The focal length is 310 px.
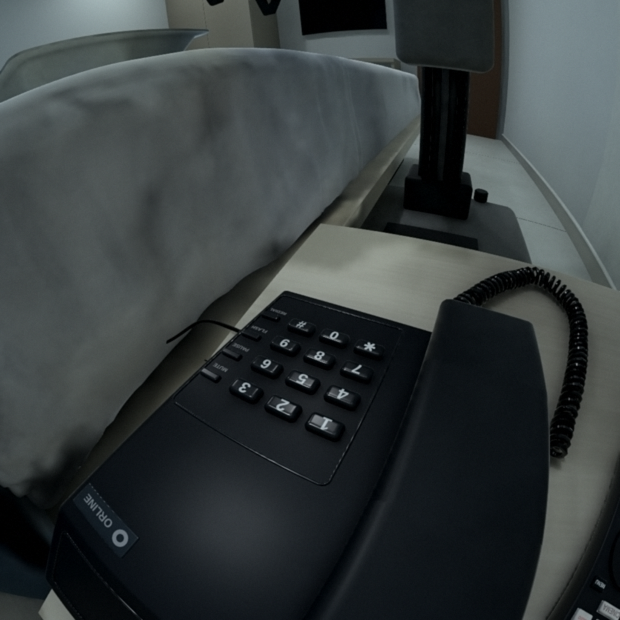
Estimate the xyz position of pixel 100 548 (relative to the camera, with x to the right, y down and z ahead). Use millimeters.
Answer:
(-64, 73, 57)

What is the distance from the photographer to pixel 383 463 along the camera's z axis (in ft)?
0.286

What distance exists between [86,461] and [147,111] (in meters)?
0.254

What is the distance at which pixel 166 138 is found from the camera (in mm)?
178

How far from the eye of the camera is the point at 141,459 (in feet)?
0.282

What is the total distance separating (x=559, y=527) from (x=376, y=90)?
823 millimetres

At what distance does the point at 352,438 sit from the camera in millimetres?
95

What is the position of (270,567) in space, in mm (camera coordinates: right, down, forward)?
(-10, 69, 61)

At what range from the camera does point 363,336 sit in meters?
0.138

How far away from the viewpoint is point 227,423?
10.1 centimetres

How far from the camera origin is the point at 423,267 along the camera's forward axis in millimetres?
226

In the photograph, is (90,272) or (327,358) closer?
(327,358)

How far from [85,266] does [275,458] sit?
15.7 centimetres

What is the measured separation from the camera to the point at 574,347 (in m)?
0.138

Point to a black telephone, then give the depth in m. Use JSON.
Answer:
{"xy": [473, 543], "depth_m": 0.045}

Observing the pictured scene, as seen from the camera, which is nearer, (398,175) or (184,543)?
(184,543)

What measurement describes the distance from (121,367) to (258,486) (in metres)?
0.167

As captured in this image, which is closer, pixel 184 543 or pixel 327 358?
pixel 184 543
